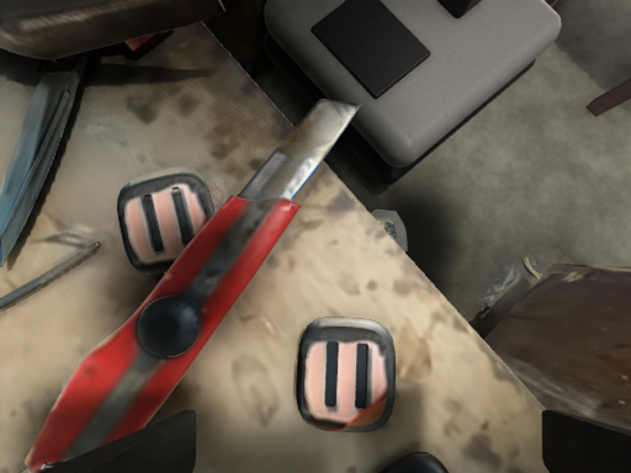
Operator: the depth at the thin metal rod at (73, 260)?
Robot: roughly 10.6 centimetres
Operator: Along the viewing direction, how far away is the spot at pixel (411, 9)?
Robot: roughly 50.0 centimetres
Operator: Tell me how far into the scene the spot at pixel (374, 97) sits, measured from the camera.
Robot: roughly 47.7 centimetres
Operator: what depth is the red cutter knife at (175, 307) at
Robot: roughly 8.7 centimetres
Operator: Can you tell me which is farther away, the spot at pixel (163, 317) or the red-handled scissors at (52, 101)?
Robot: the red-handled scissors at (52, 101)
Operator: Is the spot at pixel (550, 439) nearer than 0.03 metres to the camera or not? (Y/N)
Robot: N
